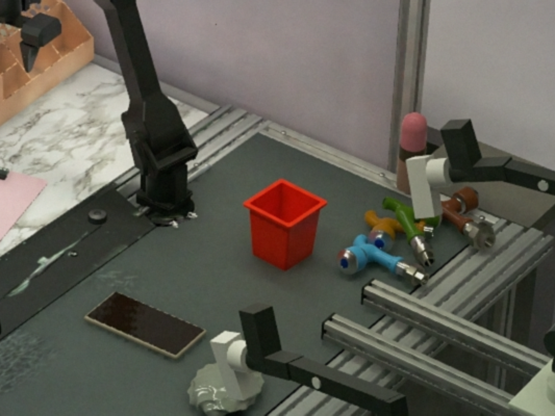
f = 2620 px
Query: What's the straight distance from the brown tap at 478,237 over to the light blue tap at 358,256 in meters? Answer in JSON.
Result: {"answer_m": 0.20}
Query: What's the straight distance from the small red bin at 285,230 over to the mobile phone at 124,325 in meters? Answer in JSON.
Result: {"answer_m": 0.28}
Query: What's the straight distance from pixel 76,335 over to pixel 108,332 in meters? Answer in JSON.
Result: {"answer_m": 0.05}
Query: What's the straight distance from pixel 336,138 over to pixel 324,288 in meters? Answer in JSON.
Result: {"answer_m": 0.38}
